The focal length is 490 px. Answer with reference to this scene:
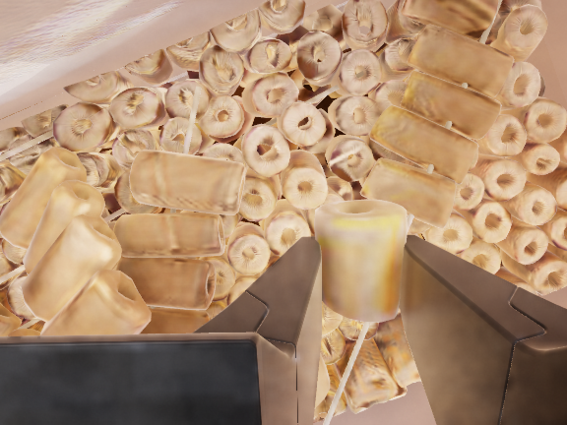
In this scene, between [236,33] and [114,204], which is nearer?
[236,33]

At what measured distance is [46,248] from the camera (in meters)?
0.178

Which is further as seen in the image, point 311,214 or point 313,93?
point 313,93

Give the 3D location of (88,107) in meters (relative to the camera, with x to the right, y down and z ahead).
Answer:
(-0.076, -0.041, 0.191)

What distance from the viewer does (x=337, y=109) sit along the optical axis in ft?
0.739

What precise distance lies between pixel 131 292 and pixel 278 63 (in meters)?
0.105

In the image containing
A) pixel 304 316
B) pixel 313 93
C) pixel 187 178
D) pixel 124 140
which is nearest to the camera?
pixel 304 316

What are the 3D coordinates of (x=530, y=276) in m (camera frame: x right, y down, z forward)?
(0.122, 0.032, 0.241)

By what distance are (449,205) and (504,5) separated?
9.9cm

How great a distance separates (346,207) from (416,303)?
27 mm

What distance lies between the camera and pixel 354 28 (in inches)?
8.45

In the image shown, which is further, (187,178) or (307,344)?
(187,178)

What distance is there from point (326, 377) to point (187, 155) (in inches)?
4.15

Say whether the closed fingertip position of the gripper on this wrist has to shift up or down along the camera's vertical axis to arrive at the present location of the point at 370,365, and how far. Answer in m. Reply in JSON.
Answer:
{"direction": "down", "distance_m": 0.059}

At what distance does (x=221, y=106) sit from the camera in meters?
0.204

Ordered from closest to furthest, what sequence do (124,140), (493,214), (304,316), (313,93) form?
(304,316), (124,140), (493,214), (313,93)

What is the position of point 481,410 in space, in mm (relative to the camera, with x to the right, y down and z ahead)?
(28, 28, 69)

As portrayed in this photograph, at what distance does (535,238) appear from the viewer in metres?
0.232

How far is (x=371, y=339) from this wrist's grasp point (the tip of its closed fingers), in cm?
14.1

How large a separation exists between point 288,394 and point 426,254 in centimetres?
4.8

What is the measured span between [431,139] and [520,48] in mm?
61

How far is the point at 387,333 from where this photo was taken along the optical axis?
234 millimetres

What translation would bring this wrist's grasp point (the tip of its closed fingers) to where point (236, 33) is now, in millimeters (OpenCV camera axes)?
(-34, -79, 76)

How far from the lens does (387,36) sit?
0.237 meters

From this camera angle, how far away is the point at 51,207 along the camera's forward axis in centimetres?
17.4

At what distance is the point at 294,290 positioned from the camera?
77 millimetres

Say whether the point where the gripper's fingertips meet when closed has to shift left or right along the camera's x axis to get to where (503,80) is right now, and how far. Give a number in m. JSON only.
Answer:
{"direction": "right", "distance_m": 0.071}
